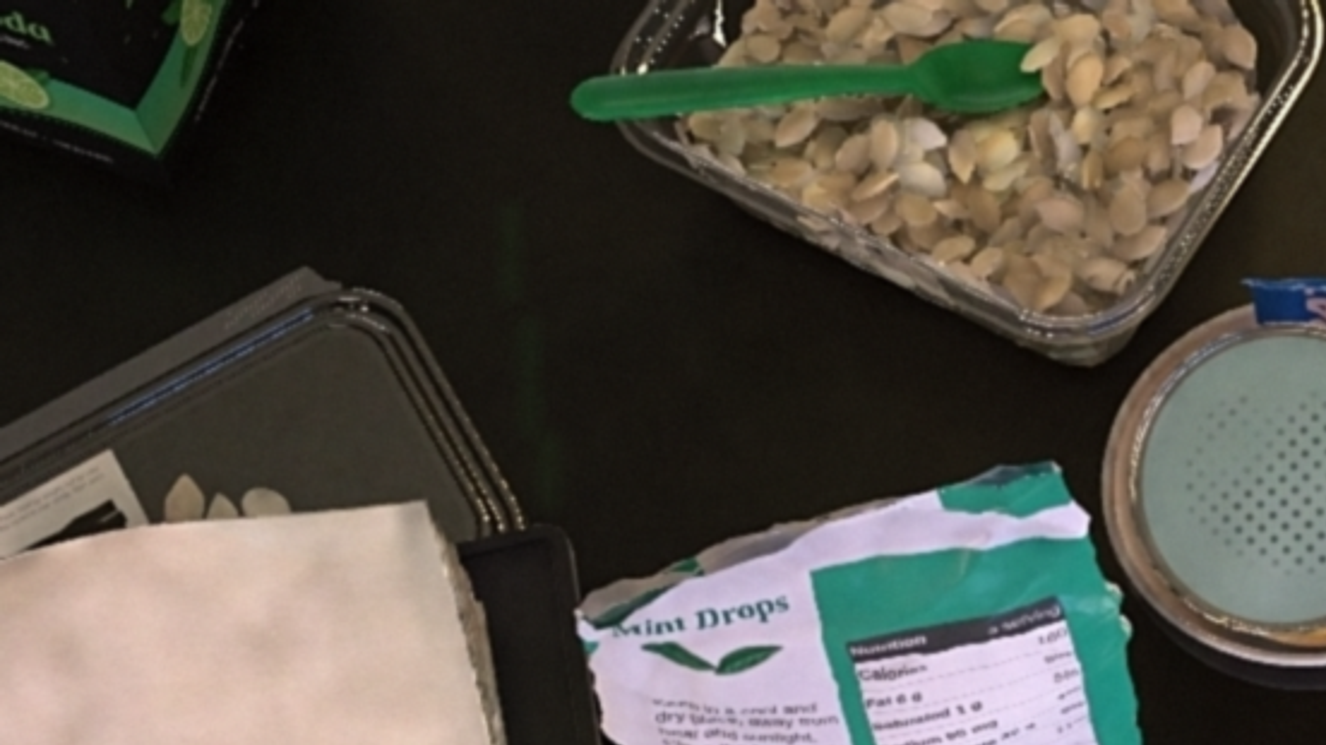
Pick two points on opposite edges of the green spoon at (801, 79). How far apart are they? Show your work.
Actual size ≈ 14.2 cm
Opposite edges: (579, 84), (1042, 75)
Size in pixels = √((1042 - 579)² + (84 - 75)²) = 463 px
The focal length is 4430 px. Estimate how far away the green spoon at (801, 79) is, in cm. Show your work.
Depth = focal length × actual size / size in pixels = 4430 × 14.2 / 463 = 135.9 cm
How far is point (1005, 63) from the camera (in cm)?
134.7
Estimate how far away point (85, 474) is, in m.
1.371
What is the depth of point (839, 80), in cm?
132.7
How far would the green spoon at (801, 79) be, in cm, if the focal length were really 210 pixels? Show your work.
Depth = focal length × actual size / size in pixels = 210 × 14.2 / 463 = 6.4 cm
